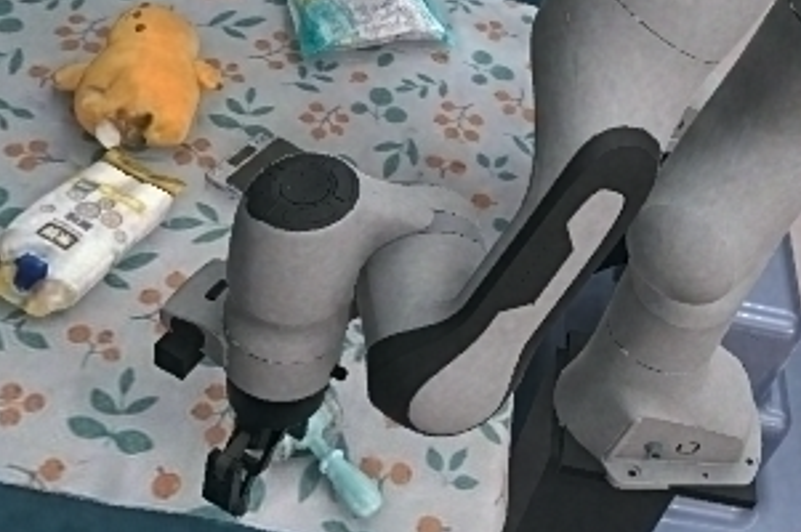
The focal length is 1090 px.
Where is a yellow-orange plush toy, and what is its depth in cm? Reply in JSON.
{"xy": [160, 107], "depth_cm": 122.2}
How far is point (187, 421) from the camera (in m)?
1.019
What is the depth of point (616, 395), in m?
1.046
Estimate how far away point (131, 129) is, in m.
1.230
